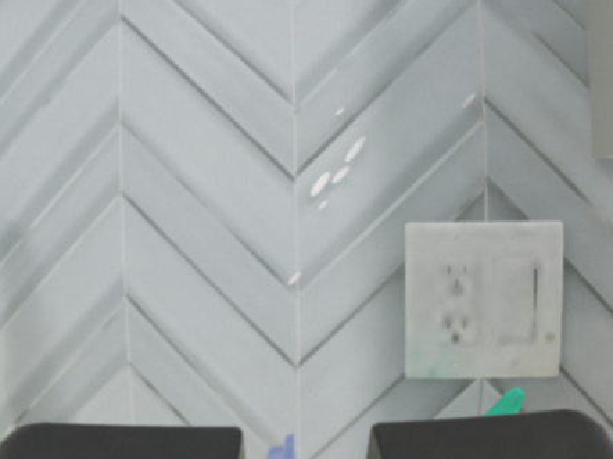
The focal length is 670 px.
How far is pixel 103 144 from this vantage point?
21.25 inches

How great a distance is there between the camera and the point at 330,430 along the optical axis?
53.0 centimetres

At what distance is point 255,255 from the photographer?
20.78 inches

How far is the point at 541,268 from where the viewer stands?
49.0 cm

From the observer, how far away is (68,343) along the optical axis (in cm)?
55.9

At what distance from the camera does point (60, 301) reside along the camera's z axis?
55.7cm

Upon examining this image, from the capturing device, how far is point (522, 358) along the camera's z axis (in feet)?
1.631

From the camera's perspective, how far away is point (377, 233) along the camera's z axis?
513 millimetres

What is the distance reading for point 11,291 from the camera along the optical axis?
0.564 meters
